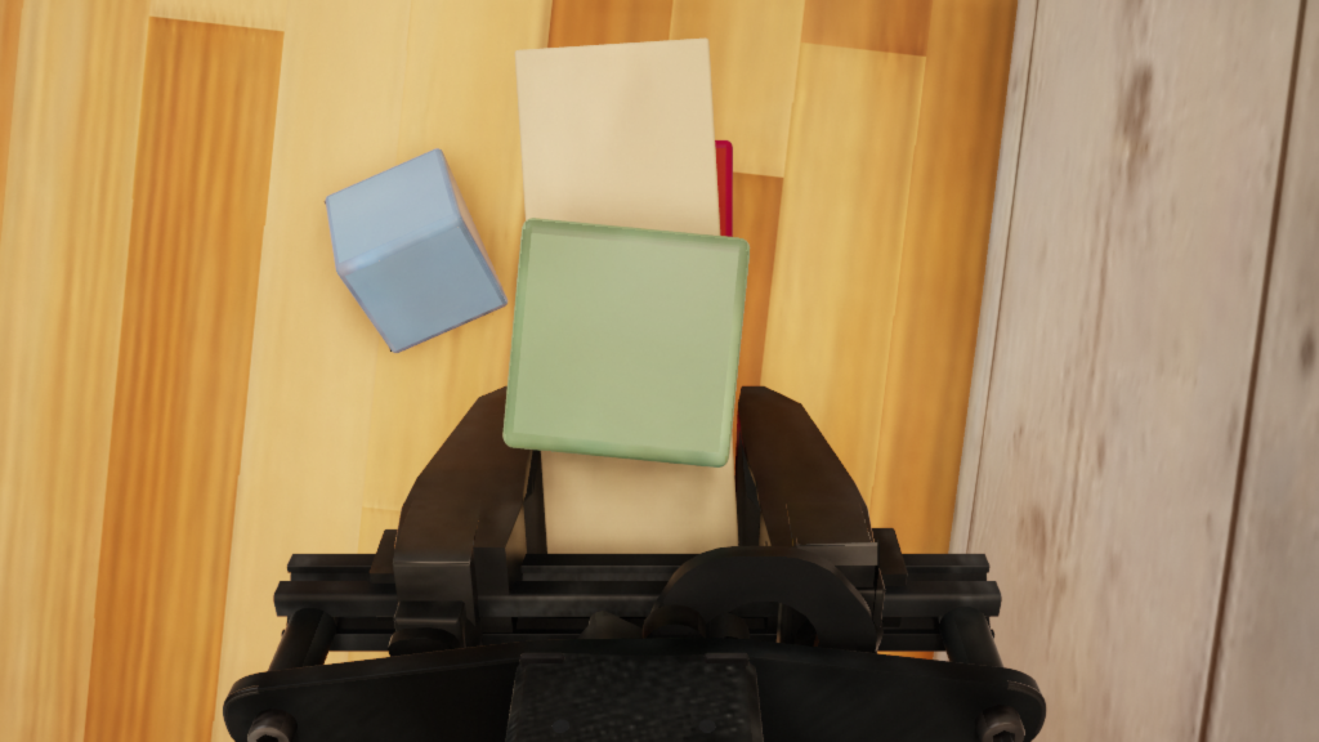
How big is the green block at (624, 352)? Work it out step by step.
True span: about 2.9 cm
Endpoints: (614, 457), (637, 228)
Span in the image = sqrt((637 - 614)^2 + (457 - 228)^2) = 230 px
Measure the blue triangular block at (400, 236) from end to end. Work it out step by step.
True span: about 4.0 cm
Endpoints: (374, 175), (443, 333)
Span in the image = sqrt((443 - 374)^2 + (333 - 175)^2) = 172 px
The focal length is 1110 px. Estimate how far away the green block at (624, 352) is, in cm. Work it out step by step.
Distance = focal length * true span / span in the image = 1110 * 2.9 / 230 = 14.0 cm
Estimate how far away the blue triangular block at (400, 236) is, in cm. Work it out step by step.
Distance = focal length * true span / span in the image = 1110 * 4.0 / 172 = 25.8 cm
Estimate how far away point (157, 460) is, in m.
0.259
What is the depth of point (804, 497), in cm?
15.8
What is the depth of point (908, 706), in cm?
13.6
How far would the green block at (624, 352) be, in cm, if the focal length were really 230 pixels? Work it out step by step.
Distance = focal length * true span / span in the image = 230 * 2.9 / 230 = 2.9 cm
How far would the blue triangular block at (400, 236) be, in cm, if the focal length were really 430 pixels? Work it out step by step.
Distance = focal length * true span / span in the image = 430 * 4.0 / 172 = 10.0 cm
